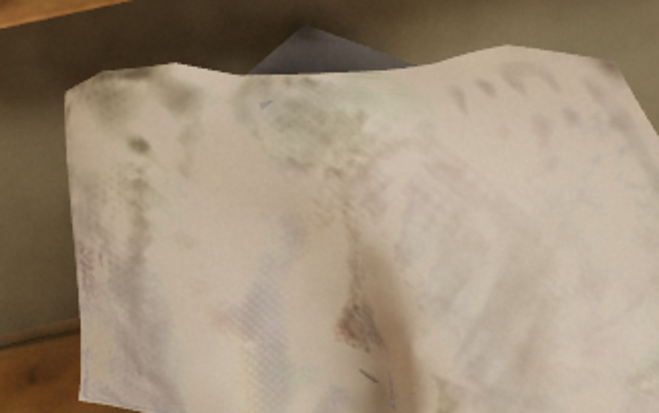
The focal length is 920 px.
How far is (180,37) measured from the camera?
32.8cm

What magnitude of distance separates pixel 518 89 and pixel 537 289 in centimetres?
5.4

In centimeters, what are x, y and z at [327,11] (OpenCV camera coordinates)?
(-0.1, -7.0, 33.6)

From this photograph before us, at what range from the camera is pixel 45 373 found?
1.288ft

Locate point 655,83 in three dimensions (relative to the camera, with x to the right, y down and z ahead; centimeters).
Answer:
(13.7, -5.1, 40.3)

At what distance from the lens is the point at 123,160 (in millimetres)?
214

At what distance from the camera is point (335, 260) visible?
0.693 feet

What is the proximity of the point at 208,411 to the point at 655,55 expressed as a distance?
0.261m

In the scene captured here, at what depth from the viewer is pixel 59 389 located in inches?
15.20

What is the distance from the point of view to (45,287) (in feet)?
1.311

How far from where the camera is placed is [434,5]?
1.136 ft

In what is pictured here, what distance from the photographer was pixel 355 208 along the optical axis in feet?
0.670

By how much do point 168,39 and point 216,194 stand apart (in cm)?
13.2

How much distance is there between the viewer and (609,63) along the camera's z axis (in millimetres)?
245

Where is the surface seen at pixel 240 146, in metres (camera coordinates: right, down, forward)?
(-0.020, -0.013, 0.207)
